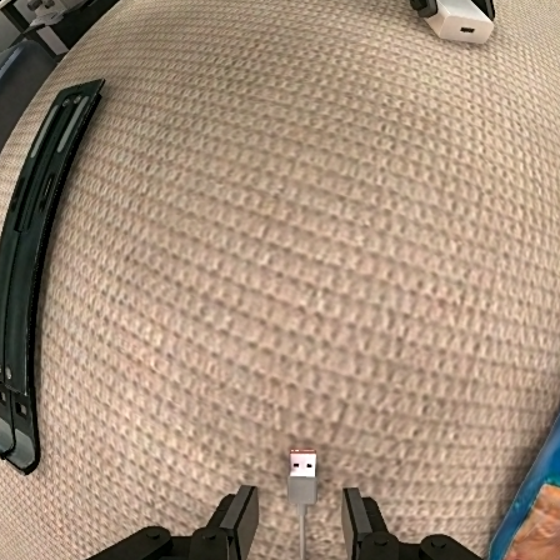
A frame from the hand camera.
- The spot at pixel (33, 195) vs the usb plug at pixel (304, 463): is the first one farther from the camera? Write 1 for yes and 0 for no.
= 1
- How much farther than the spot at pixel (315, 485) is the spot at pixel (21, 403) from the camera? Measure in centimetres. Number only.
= 3
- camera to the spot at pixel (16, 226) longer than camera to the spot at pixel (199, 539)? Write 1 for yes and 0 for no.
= 1
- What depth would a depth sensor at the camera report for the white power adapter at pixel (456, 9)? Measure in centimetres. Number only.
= 13
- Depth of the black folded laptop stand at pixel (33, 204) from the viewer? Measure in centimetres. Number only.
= 16
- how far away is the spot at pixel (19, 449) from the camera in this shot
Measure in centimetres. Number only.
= 13
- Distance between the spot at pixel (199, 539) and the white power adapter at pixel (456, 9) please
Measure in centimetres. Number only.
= 34
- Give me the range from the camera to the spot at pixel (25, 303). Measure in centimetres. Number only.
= 14
